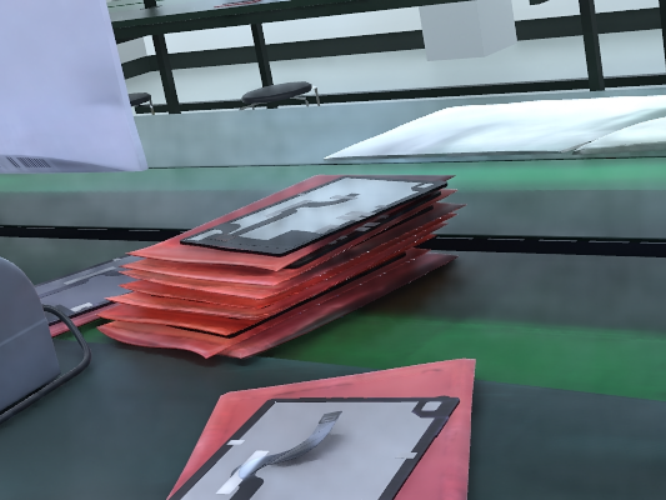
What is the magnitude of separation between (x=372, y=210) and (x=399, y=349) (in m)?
0.200

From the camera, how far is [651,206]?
4.307 ft

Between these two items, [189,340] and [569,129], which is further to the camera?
[569,129]

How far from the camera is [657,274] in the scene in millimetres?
1113

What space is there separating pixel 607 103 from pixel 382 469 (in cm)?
109.3

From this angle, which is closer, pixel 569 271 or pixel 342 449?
pixel 342 449

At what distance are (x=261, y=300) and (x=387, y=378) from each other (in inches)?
7.42

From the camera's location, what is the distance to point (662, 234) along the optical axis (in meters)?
1.218

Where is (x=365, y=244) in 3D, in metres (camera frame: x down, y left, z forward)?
(-0.005, -0.030, 1.186)

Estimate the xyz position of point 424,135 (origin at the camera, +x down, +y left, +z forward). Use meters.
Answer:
(-0.161, -0.128, 1.794)

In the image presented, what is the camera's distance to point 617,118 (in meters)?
1.685

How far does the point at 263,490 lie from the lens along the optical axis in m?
0.814

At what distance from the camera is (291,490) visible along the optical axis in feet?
2.648

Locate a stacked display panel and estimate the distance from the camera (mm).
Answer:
[305,214], 1244 mm

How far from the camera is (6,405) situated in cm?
106.6

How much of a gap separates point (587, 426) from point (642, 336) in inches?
6.37

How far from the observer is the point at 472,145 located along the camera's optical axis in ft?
5.528

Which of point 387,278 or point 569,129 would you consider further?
point 569,129
